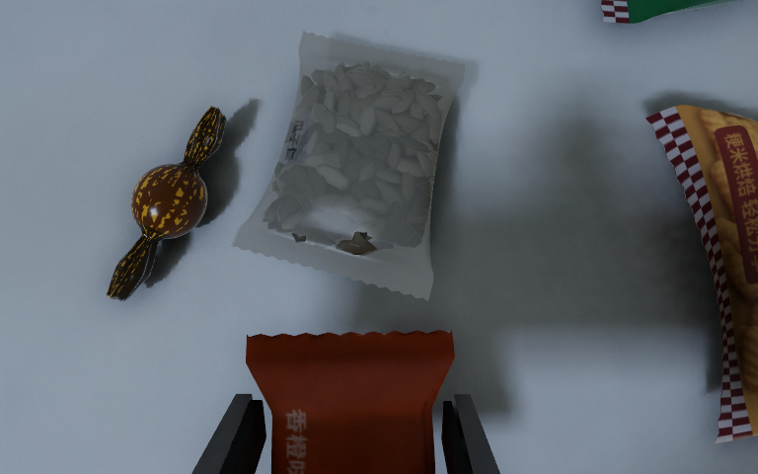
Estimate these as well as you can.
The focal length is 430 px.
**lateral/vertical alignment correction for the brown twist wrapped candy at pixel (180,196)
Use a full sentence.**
To point right at the brown twist wrapped candy at pixel (180,196), I need to shift 61 millimetres left and 45 millimetres up.

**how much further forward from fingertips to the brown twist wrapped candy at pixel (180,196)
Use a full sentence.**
The remaining forward travel before the fingers are even with the brown twist wrapped candy at pixel (180,196) is 54 millimetres.

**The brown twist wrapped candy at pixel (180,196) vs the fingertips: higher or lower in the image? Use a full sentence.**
The brown twist wrapped candy at pixel (180,196) is higher in the image.

